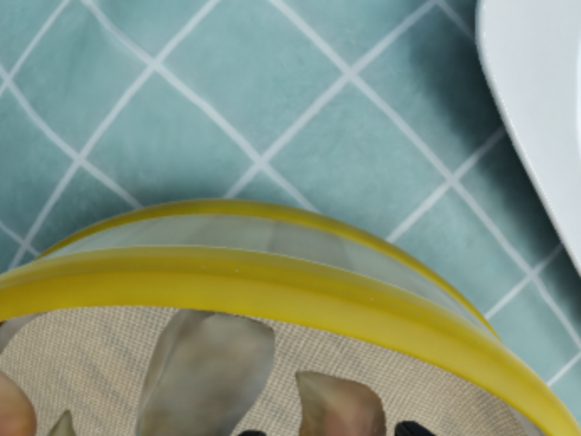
Find the distance between the orange dumpling at (x=0, y=406) and the camera. (Unit: cm) Leave out the unit.

11.1

Find the distance between the yellow rimmed steamer basket at (x=148, y=254) and the camera. (Unit: cm) Leave out the unit.

7.9

Find the distance between the point at (x=465, y=74) and the camera. (Unit: cm) Leave out the unit.

13.1

Find the distance between the point at (x=120, y=163) and the camera. (Unit: cm) Leave out the unit.

13.8

Find the distance between the point at (x=393, y=205) and the camera. (Unit: cm) Leave out the unit.

14.0

Find the distance between the point at (x=543, y=175) and the camera. (Unit: cm) Leave out the unit.

11.8

How far off is the point at (x=472, y=349) from whoever took this picture? (Unit: cm) Leave out the unit.

7.4

In this picture, how far from the camera is the point at (x=353, y=428)? (Unit: cm) Leave out the unit.

10.7

